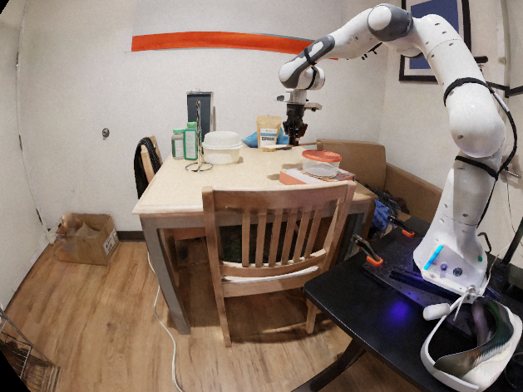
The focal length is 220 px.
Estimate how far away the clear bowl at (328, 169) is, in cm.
84.9
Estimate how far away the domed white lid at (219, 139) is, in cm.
107.6
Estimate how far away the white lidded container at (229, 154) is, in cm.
108.8
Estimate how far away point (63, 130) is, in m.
1.084
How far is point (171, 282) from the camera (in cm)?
76.4
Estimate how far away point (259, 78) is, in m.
1.404
